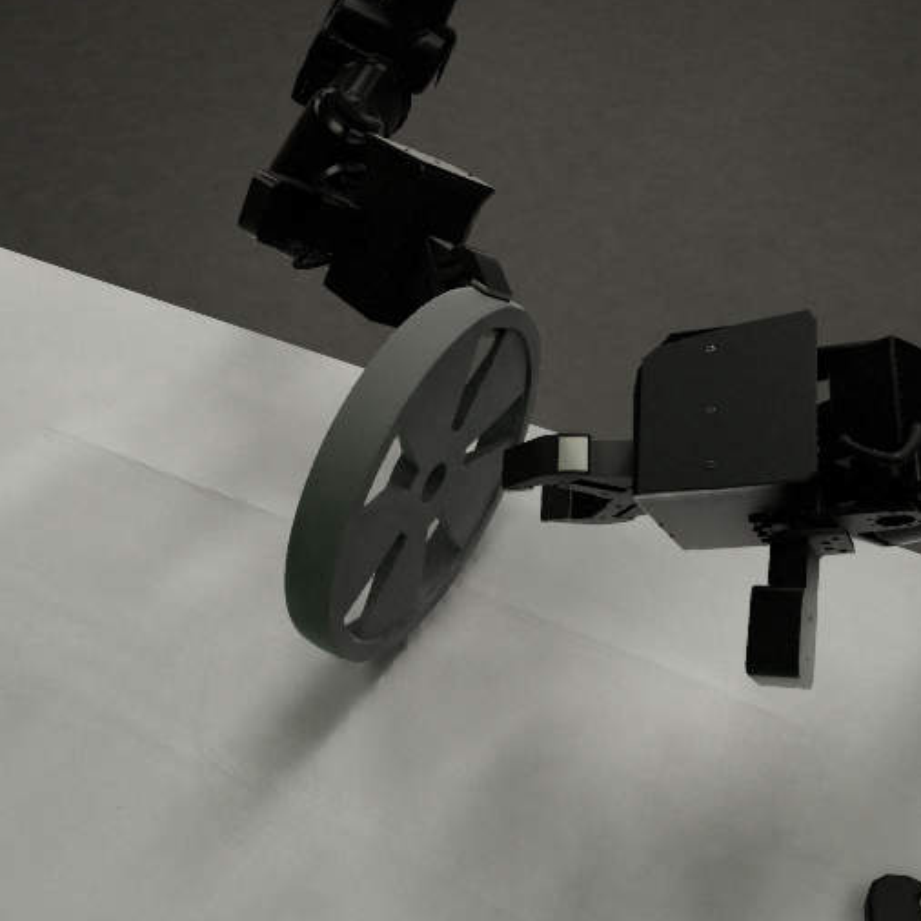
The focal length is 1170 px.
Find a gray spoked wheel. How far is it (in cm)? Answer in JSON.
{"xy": [333, 508], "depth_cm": 73.9}
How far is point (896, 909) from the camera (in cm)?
76.4
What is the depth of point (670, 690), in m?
0.916
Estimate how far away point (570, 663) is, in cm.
93.7
